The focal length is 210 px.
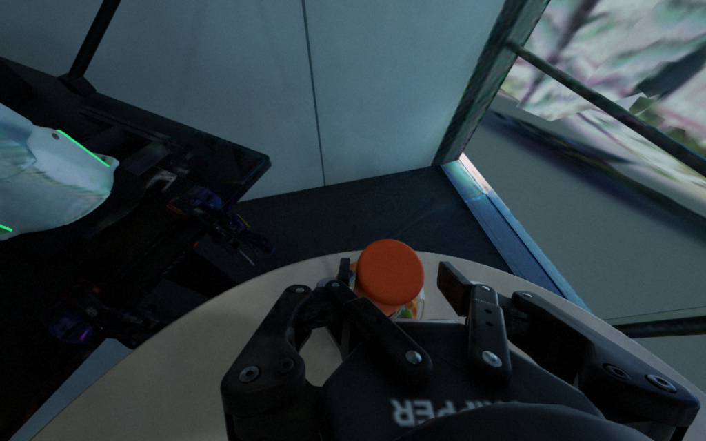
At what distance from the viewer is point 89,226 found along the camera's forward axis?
1.184 feet

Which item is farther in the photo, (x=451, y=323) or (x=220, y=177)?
(x=220, y=177)

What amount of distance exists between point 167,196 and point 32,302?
0.749ft

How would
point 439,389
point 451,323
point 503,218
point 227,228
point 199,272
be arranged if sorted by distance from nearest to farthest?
1. point 439,389
2. point 451,323
3. point 227,228
4. point 199,272
5. point 503,218

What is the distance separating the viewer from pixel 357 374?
0.068m

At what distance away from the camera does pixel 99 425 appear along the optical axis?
222 millimetres

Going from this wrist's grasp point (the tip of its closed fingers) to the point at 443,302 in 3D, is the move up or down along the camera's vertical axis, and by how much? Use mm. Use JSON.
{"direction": "down", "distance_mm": 80}

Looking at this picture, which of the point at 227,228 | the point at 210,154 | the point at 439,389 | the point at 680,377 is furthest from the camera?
the point at 210,154

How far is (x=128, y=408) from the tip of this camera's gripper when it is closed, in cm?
32.6

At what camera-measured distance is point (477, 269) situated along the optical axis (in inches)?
13.02

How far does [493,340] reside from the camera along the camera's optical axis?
7.6cm

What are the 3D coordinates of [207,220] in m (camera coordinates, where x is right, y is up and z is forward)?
(-0.263, -0.001, 0.384)

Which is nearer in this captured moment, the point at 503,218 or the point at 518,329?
the point at 518,329

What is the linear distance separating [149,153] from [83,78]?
1.375ft

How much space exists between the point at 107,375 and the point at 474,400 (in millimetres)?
387

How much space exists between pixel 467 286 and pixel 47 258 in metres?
0.611

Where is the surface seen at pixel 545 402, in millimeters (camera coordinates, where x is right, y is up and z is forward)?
(56, -53, 62)

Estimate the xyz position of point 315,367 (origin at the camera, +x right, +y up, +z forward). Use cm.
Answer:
(-4.5, -17.7, 25.6)

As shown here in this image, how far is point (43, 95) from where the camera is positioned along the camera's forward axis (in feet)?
2.018

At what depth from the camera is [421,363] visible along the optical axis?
66 millimetres

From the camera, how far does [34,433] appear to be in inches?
25.37

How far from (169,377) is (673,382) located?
382 mm

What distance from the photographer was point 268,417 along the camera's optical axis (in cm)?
6.2

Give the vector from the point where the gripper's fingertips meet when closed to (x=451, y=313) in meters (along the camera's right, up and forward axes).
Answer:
(0.105, -0.091, 0.125)

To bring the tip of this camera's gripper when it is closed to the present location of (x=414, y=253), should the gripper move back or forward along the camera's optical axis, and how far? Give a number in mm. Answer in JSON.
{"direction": "back", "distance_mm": 41}

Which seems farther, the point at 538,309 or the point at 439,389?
the point at 538,309

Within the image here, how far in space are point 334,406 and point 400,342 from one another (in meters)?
0.028
